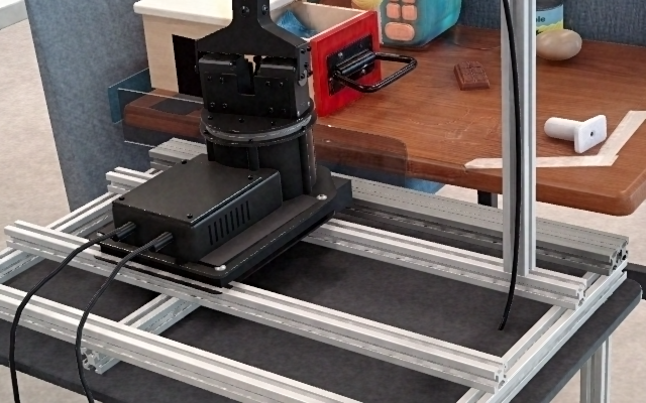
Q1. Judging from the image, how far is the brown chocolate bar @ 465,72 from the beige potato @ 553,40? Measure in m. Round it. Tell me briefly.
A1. Estimated: 0.1 metres.

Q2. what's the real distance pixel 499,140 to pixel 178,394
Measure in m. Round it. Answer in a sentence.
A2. My estimate is 0.5 metres.

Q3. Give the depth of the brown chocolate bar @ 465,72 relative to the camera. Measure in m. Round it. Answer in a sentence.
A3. The depth is 1.5 metres.

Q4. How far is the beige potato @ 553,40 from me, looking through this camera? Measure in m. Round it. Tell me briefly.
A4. Roughly 1.5 metres from the viewpoint.

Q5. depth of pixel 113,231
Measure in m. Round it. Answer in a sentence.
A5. The camera is 1.1 metres from pixel 113,231.

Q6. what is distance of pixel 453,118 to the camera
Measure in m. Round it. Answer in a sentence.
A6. Its depth is about 1.4 metres.

